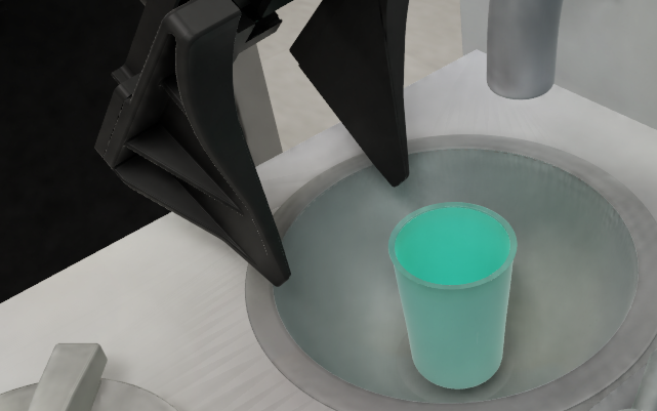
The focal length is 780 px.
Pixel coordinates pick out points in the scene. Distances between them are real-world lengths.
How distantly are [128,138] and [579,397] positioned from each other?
0.571ft

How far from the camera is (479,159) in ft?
1.173

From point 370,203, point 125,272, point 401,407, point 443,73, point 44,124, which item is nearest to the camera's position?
point 401,407

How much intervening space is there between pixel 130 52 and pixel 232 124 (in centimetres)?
6.0

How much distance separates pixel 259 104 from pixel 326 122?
0.643 metres

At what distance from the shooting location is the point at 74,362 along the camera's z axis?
0.262 metres

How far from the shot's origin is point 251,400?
0.879 feet

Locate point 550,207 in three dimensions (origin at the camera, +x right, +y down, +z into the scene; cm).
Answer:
(9.8, 0.1, 34.6)

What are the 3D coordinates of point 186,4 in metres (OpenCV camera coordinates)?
(-0.039, -0.056, 0.216)

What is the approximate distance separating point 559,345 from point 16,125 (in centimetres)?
39.2

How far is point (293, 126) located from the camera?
50.93 inches

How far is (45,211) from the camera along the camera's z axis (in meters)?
0.580

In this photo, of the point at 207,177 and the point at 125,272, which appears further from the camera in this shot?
the point at 125,272

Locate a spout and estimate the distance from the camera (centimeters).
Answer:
(524, 13), 19.9 centimeters

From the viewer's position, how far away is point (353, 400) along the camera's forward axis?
26.0cm

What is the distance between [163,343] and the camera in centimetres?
29.5

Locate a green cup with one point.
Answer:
(466,277)

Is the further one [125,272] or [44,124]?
[44,124]

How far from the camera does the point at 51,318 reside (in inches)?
12.41
